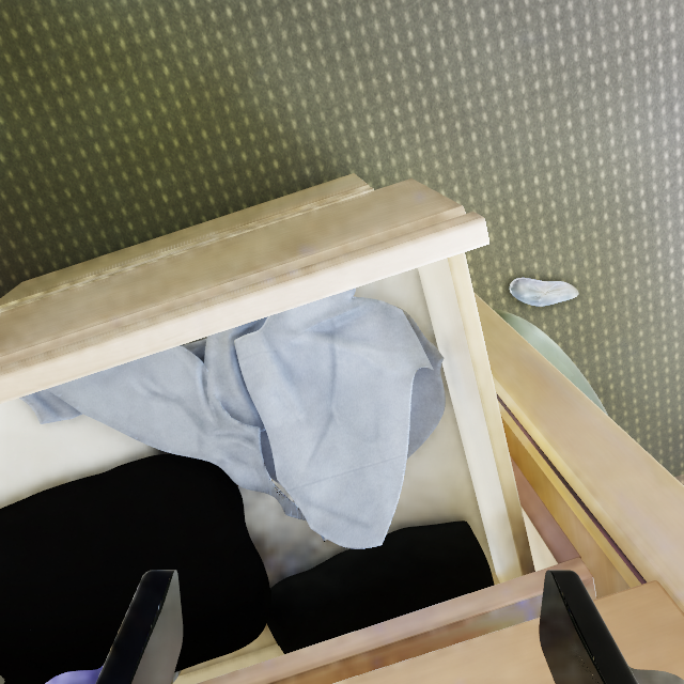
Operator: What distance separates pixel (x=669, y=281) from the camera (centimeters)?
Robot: It's roughly 126.2 centimeters from the lens.
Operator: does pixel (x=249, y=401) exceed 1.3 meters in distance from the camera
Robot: No
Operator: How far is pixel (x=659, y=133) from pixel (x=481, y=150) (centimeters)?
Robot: Estimated: 34.6 centimeters.
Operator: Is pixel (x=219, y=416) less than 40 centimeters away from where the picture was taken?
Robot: No
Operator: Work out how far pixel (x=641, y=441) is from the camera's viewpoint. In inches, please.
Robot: Looks like 55.5 inches.
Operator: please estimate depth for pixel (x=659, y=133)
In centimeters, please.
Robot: It's about 114.1 centimeters away.
